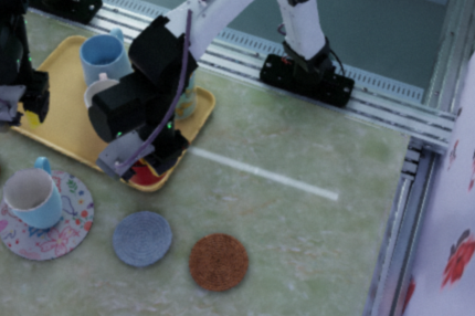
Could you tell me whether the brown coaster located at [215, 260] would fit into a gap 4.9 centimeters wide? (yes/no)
no
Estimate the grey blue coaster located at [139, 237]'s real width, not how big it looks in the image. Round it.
10 centimeters
